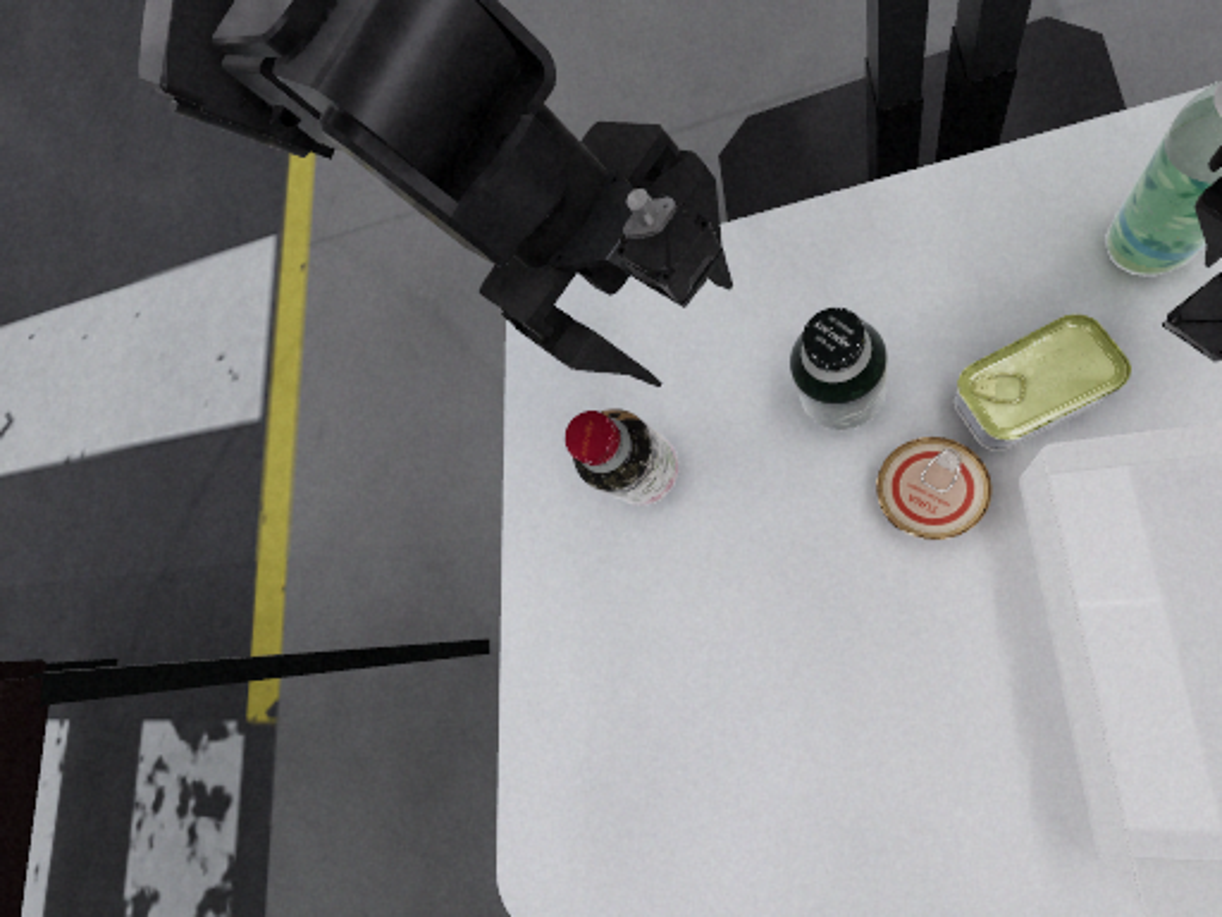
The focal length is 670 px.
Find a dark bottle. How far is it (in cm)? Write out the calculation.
Location: (860, 383)
Opposite edges: (797, 389), (887, 364)
Apparent size = √((887 − 797)² + (389 − 364)²) = 93 px
True size ≈ 6.2 cm
Depth = focal length × true size / apparent size = 670 × 6.2 / 93 = 44.7 cm
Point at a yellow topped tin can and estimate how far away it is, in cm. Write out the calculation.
Location: (1065, 354)
Opposite edges: (1018, 339), (1062, 422)
Apparent size = √((1062 − 1018)² + (422 − 339)²) = 94 px
True size ≈ 6.6 cm
Depth = focal length × true size / apparent size = 670 × 6.6 / 94 = 47.0 cm
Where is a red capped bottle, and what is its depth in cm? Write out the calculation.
Location: (640, 445)
Opposite edges: (611, 495), (649, 426)
Apparent size = √((649 − 611)² + (495 − 426)²) = 79 px
True size ≈ 6.1 cm
Depth = focal length × true size / apparent size = 670 × 6.1 / 79 = 51.7 cm
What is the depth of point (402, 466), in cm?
165.6
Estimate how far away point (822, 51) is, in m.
1.468
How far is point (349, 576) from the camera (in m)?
1.646
